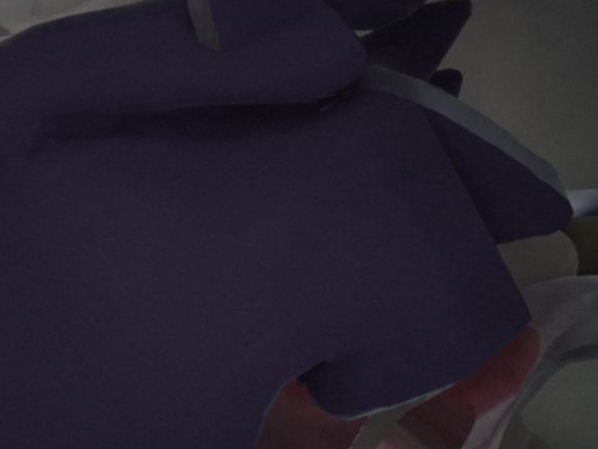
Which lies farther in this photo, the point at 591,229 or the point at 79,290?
the point at 591,229

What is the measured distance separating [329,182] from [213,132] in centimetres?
1.9

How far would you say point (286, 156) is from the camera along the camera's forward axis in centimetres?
6.4

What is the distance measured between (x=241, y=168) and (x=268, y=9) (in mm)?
18

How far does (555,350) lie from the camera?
111 mm

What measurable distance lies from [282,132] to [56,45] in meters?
0.03

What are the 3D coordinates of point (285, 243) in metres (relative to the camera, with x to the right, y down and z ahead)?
(-0.002, 0.002, 0.061)

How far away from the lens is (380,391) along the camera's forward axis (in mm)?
60

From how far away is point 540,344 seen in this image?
94 millimetres

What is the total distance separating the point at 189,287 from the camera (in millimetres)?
62

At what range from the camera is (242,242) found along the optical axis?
0.201 feet

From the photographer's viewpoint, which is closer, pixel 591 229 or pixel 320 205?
pixel 320 205

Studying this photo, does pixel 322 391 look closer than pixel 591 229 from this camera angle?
Yes

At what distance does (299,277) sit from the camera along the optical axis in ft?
0.20

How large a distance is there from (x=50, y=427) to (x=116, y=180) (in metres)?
0.03

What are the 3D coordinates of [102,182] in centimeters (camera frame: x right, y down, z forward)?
(-2.4, -0.5, 6.6)

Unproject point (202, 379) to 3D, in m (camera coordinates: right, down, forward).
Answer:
(-0.011, 0.017, 0.061)

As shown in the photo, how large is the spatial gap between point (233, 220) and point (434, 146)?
0.94 inches

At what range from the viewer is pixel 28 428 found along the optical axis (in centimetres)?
6.3

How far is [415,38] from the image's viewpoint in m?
0.11
